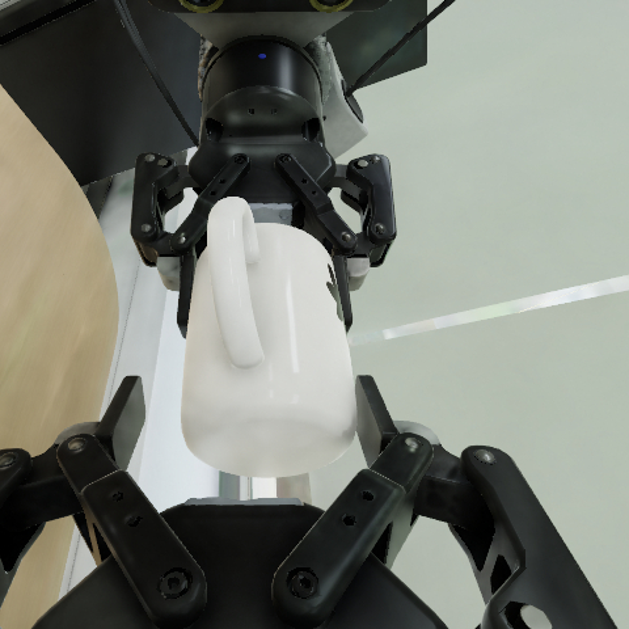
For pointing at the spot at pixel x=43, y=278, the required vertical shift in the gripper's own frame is down.
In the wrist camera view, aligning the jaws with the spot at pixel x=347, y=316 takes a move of 0.045 m to the right and 0.020 m up.
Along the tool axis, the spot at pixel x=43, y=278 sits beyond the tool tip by 0.308 m.
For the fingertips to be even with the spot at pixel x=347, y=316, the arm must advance 0.019 m.
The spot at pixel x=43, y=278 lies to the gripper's left.
